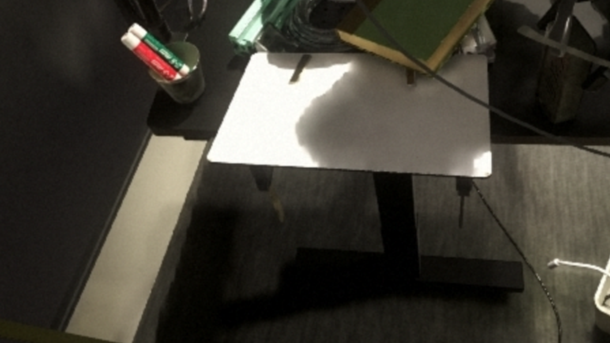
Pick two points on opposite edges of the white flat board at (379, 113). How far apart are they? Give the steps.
Physical size ≈ 30.0 cm
Opposite edges: (230, 105), (489, 120)
Size in pixels = √((489 − 230)² + (120 − 105)²) = 259 px
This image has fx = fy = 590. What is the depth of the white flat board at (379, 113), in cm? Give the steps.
Depth = focal length × physical size ÷ size in pixels = 590 × 30.0 ÷ 259 = 68.3 cm
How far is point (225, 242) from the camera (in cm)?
176.0
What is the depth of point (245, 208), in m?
1.821
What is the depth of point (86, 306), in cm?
170.9
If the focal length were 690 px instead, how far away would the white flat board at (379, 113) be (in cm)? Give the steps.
Depth = focal length × physical size ÷ size in pixels = 690 × 30.0 ÷ 259 = 79.9 cm
